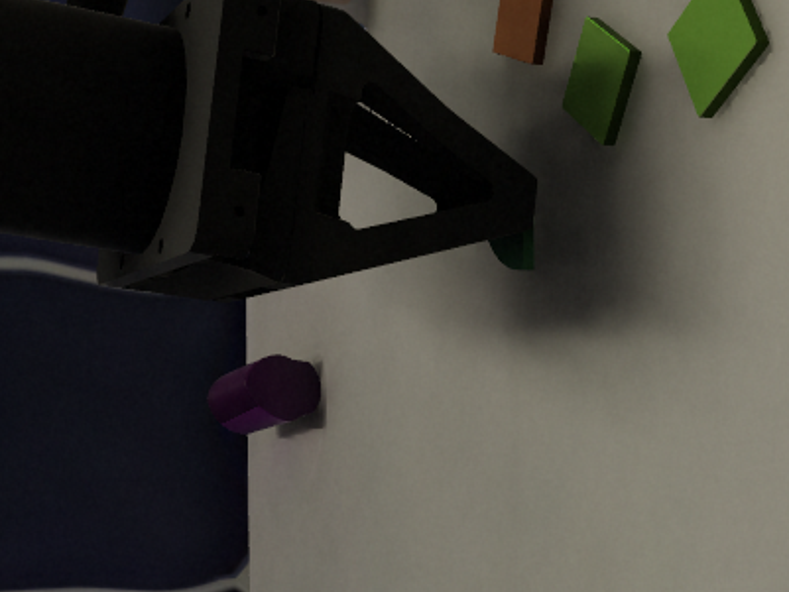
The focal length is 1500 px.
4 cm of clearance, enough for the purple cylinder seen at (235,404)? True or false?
True.
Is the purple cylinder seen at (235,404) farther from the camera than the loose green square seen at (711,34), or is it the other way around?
purple cylinder
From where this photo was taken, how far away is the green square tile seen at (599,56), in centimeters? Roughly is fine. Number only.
39
